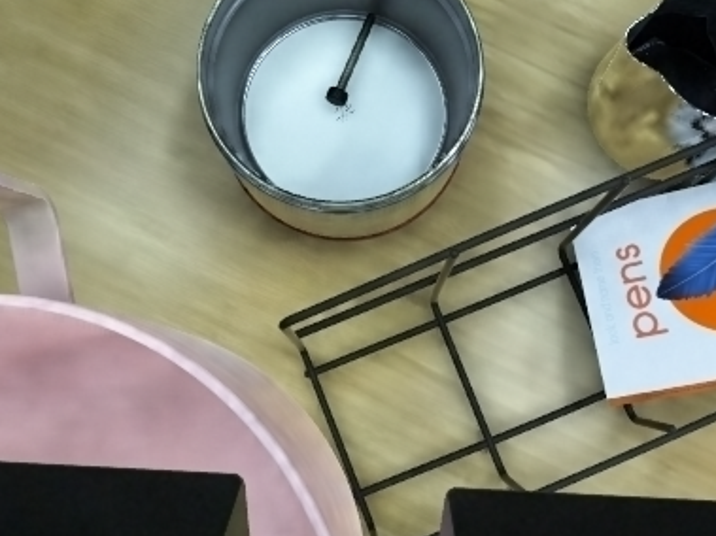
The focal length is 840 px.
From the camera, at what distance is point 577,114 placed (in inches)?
16.35

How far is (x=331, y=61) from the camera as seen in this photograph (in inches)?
15.46

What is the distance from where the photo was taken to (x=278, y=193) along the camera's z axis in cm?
32.3

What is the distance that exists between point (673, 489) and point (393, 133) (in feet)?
0.69

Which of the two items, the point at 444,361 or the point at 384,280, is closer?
the point at 384,280

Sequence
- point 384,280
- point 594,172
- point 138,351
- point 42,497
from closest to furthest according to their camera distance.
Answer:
point 42,497
point 138,351
point 384,280
point 594,172

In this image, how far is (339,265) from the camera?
1.333ft

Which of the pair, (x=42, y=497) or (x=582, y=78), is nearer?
(x=42, y=497)

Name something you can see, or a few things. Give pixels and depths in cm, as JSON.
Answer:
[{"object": "black wire rack", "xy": [448, 268], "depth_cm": 31.3}, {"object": "dark metallic rod", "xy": [340, 97], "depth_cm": 38.1}, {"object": "silver metal container", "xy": [263, 97], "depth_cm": 39.1}]

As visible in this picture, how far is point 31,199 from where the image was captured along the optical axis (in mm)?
192

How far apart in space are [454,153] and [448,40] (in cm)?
6.4

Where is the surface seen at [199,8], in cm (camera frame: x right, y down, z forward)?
(-8.0, -13.1, 42.4)

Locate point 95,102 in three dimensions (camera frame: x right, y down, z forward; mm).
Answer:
(-130, -82, 418)

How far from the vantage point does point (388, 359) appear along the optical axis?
400mm

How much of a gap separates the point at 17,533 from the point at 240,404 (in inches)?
3.49

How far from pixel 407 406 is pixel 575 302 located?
0.10m

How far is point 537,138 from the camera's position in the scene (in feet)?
1.36

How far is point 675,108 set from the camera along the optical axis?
33.7 cm
